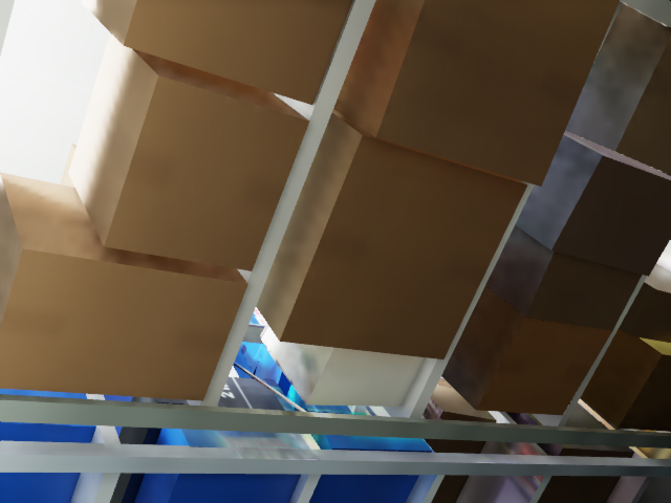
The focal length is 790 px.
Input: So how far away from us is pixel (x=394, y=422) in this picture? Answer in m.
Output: 1.51 m
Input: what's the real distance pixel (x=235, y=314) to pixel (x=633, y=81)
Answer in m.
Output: 0.83 m
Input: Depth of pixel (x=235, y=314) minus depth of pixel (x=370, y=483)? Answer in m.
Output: -0.39 m
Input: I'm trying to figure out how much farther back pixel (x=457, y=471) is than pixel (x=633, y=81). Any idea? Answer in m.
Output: 0.26 m
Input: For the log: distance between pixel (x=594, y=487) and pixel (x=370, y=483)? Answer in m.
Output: 0.80 m
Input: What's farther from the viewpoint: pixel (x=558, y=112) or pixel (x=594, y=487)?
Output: Pixel (x=594, y=487)
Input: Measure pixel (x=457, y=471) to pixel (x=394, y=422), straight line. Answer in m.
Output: 0.27 m
